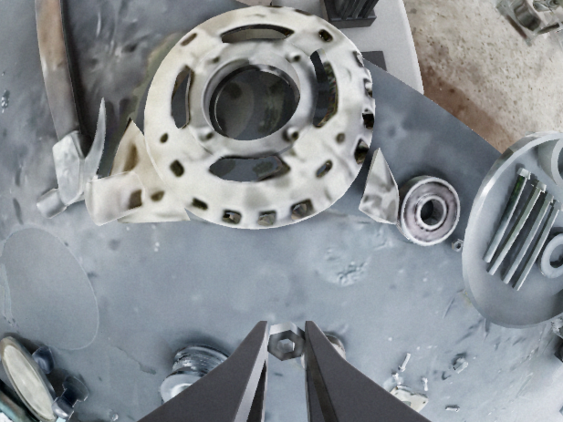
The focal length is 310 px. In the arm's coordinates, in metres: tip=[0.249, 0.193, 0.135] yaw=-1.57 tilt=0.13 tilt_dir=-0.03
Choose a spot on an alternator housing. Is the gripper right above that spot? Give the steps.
Alternator housing: at (217, 56)
Where the gripper would land: (286, 248)
Offset right in the picture ≈ -0.036 m
Offset up in the picture ≈ 0.113 m
Picture right, in the arm's axes = (cos(yaw), sin(yaw)) = (cos(-1.57), sin(-1.57)) = (0.001, -1.000)
Picture up, in the arm's axes = (-sin(yaw), cos(yaw)) = (1.000, 0.001)
Move = offset right * picture right + offset up * picture up = -0.036 * (0.001, -1.000) + 0.113 * (1.000, 0.001) = (0.113, 0.036) m
Goal = tip + move = (0.249, 0.193) + (0.113, 0.036) = (0.362, 0.229) m
Distance to move = sqrt(0.113^2 + 0.036^2) = 0.119 m
Lined up (within 0.02 m)? 0.119 >= 0.02, so no
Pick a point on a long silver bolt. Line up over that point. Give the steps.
Long silver bolt: at (506, 218)
Where the gripper would land: (286, 248)
Offset right in the picture ≈ 0.121 m
Offset up in the picture ≈ 0.038 m
Picture right, in the arm's axes = (cos(yaw), sin(yaw)) = (cos(-1.57), sin(-1.57)) = (0.001, -1.000)
Picture up, in the arm's axes = (-sin(yaw), cos(yaw)) = (1.000, 0.001)
Move = offset right * picture right + offset up * picture up = 0.121 * (0.001, -1.000) + 0.038 * (1.000, 0.001) = (0.038, -0.121) m
Goal = tip + move = (0.249, 0.193) + (0.038, -0.121) = (0.287, 0.072) m
Distance to move = sqrt(0.038^2 + (-0.121)^2) = 0.127 m
Already lined up (within 0.02 m)? 0.127 >= 0.02, so no
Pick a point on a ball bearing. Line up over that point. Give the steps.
Ball bearing: at (440, 197)
Where the gripper would land: (286, 248)
Offset right in the picture ≈ 0.101 m
Offset up in the picture ≈ 0.040 m
Picture right, in the arm's axes = (cos(yaw), sin(yaw)) = (cos(-1.57), sin(-1.57)) = (0.001, -1.000)
Picture up, in the arm's axes = (-sin(yaw), cos(yaw)) = (1.000, 0.001)
Move = offset right * picture right + offset up * picture up = 0.101 * (0.001, -1.000) + 0.040 * (1.000, 0.001) = (0.040, -0.101) m
Goal = tip + move = (0.249, 0.193) + (0.040, -0.101) = (0.289, 0.092) m
Distance to move = sqrt(0.040^2 + (-0.101)^2) = 0.109 m
Already lined up (within 0.02 m)? 0.109 >= 0.02, so no
